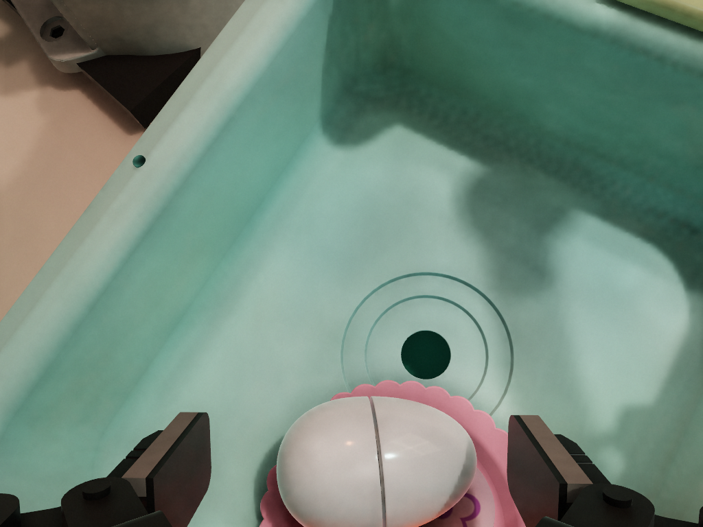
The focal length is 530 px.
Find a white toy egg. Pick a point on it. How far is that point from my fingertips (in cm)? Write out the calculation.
Where the fingertips would meet: pixel (358, 439), depth ≈ 14.8 cm
White toy egg: pixel (399, 473), depth ≈ 14.2 cm
Ahead = object depth - fingertip depth = 14.2 - 14.8 = -0.6 cm
Right of the fingertips ≈ 1.1 cm
Down from the fingertips ≈ 0.7 cm
Distance = √(ahead² + right² + down²) = √((-0.6)² + 1.1² + 0.7²) = 1.4 cm
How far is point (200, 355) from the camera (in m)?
0.20
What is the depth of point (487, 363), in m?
0.19
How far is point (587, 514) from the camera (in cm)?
9.2
